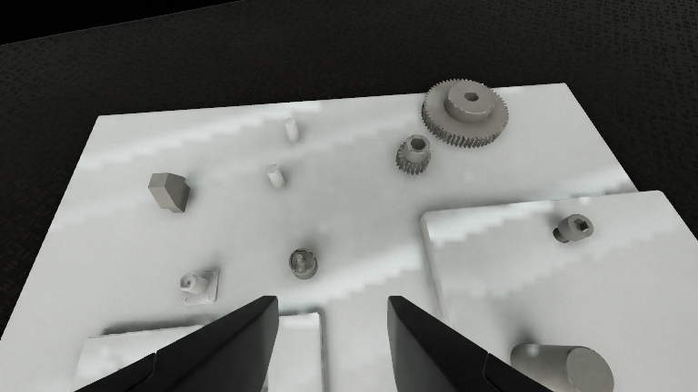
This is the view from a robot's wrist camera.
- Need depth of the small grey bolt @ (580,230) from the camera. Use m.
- 0.145 metres
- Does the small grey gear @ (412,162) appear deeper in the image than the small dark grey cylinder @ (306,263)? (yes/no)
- yes
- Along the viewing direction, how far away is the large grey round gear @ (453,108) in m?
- 0.194 metres
